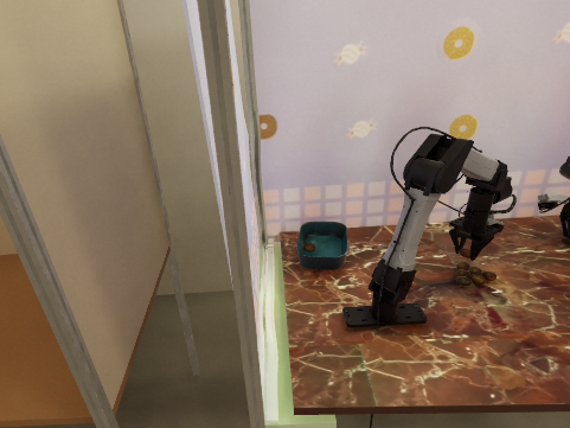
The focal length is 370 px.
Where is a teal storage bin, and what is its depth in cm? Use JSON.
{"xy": [334, 232], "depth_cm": 137.7}
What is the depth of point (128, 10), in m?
1.638
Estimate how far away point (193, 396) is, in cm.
171.7
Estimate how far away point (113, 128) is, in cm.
95.8
